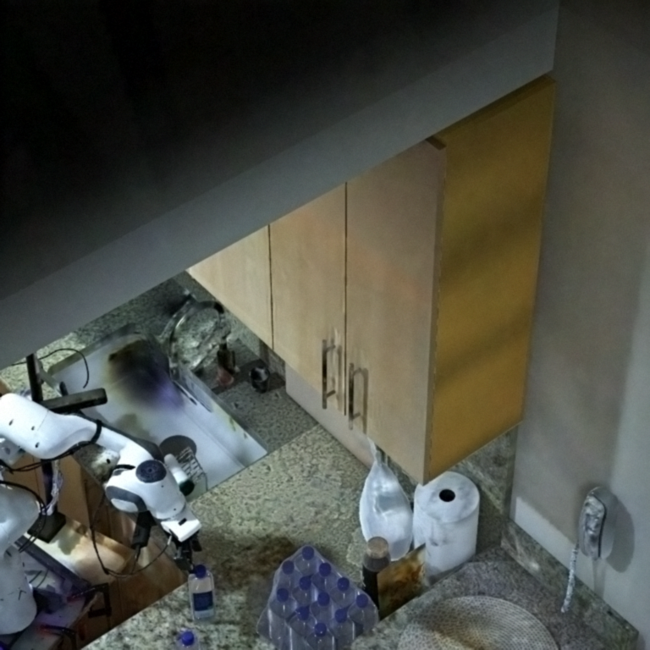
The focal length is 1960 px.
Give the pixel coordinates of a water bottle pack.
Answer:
[302, 592]

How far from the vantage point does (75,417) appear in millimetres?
4618

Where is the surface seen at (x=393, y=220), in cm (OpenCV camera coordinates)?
(14.0, -21.4, 401.2)

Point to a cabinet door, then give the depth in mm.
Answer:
(377, 346), 4322 mm

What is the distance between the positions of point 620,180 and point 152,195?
1.043 meters

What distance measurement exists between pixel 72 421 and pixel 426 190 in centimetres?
119.8

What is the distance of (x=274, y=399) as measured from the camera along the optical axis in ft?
17.870

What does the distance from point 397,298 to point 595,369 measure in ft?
1.553

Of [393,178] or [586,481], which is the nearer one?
[393,178]

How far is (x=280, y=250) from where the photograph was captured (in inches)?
176.42

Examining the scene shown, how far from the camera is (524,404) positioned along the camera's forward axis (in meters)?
4.564

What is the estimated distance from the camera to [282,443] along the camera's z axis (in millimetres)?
5335

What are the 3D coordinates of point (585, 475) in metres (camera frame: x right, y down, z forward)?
(0.598, 0.345, 4.494)

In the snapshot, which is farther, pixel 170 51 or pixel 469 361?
pixel 469 361

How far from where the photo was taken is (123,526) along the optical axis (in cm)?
538.8

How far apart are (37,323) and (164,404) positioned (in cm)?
243.9

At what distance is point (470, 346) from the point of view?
4246mm

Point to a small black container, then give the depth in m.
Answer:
(256, 375), 5.476 m

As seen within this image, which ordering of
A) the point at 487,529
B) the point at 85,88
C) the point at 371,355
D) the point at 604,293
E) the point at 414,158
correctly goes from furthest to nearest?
the point at 487,529 > the point at 371,355 > the point at 604,293 > the point at 414,158 > the point at 85,88

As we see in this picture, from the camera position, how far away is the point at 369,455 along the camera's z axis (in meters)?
5.229
